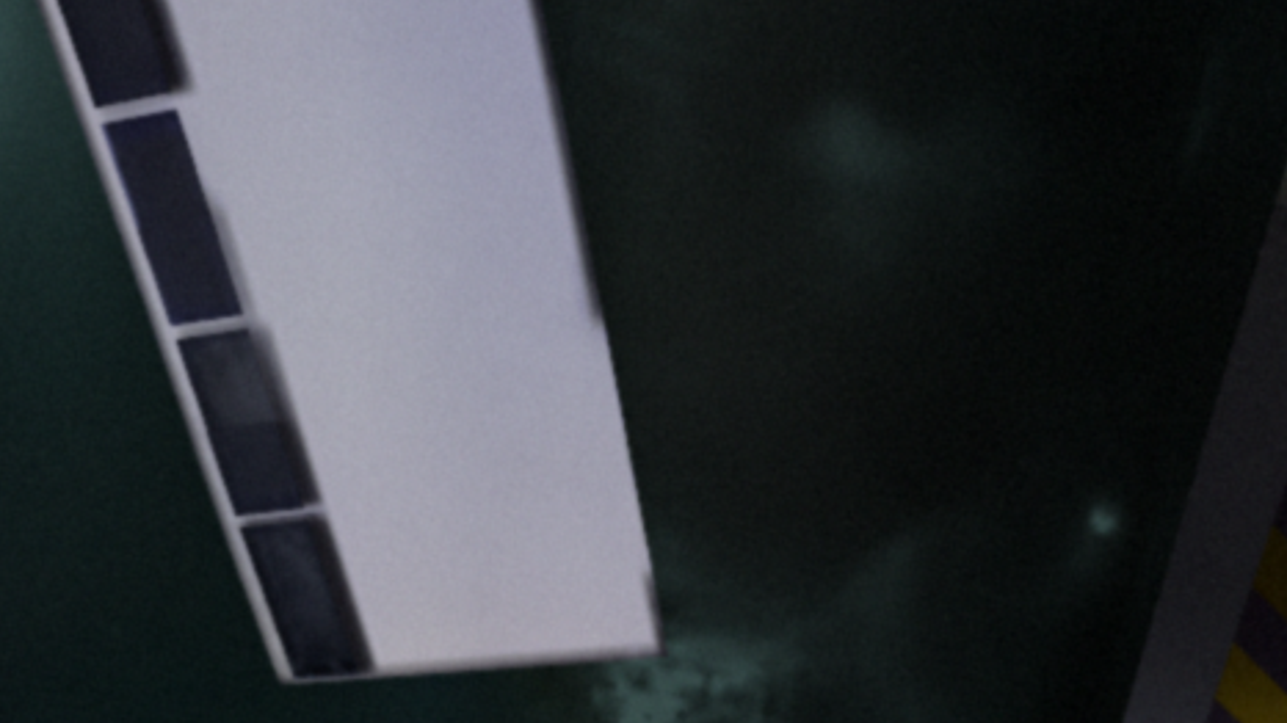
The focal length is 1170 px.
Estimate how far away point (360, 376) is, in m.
0.238
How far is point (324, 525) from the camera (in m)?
0.255
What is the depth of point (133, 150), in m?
0.225
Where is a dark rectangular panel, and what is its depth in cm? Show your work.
Pixel: (219, 395)
Edges: (211, 334), (241, 424)
Size in pixels = sqrt((241 - 211)^2 + (424 - 334)^2) = 95 px
True size ≈ 2.0 cm
Distance = focal length * true size / size in pixels = 1170 * 2.0 / 95 = 24.6 cm
